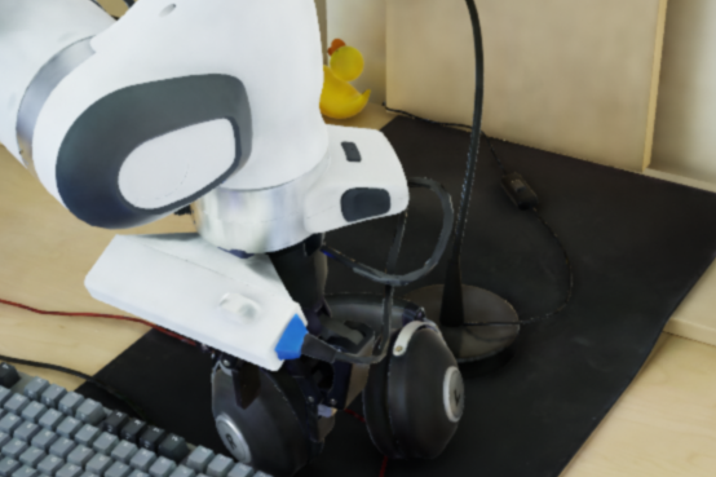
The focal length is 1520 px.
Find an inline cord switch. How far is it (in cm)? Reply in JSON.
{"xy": [515, 188], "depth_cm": 151.7}
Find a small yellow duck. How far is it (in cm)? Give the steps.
Pixel: (350, 66)
Opposite edges: (342, 118), (350, 46)
Size in pixels = √((350 − 342)² + (118 − 46)²) = 72 px
Physical size ≈ 8.0 cm
Depth = focal length × physical size / size in pixels = 1520 × 8.0 / 72 = 168.9 cm
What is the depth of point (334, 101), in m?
1.670
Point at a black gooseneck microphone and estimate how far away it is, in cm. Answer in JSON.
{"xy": [476, 347], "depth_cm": 131.0}
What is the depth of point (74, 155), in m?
0.779
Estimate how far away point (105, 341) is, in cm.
137.0
